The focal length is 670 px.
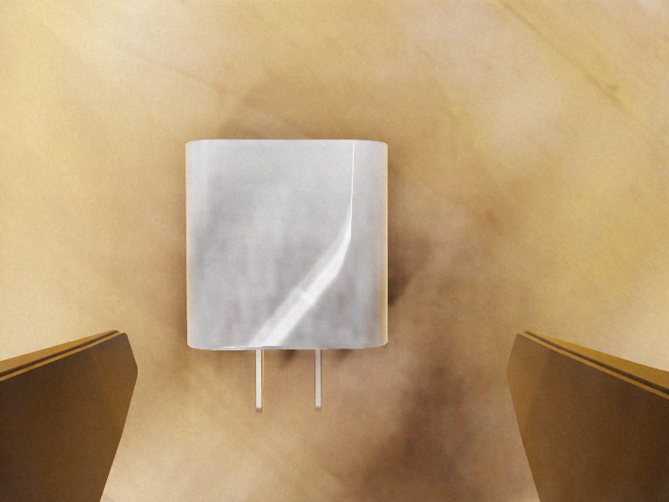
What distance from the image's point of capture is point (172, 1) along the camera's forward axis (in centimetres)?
15.9

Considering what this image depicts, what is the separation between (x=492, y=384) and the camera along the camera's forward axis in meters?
0.165

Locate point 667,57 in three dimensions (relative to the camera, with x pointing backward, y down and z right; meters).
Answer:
(-0.164, -0.047, 0.081)

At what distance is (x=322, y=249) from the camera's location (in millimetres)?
133

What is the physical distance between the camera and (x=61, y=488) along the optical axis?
0.093m

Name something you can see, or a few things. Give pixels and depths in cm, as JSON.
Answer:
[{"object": "white charging adapter", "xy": [297, 235], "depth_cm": 13.3}]

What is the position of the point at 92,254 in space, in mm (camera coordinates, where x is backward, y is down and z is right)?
(-159, 1, -57)

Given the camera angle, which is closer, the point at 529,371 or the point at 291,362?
the point at 529,371

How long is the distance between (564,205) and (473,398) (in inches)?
2.05

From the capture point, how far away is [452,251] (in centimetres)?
16.3

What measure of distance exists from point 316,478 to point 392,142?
0.272 ft

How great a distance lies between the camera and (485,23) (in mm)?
162

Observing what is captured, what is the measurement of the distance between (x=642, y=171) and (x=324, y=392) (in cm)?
9.4

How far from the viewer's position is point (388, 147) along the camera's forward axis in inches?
6.37

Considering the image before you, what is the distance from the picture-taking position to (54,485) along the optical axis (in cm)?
9.1

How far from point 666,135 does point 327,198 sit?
0.296ft

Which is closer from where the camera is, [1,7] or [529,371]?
[529,371]
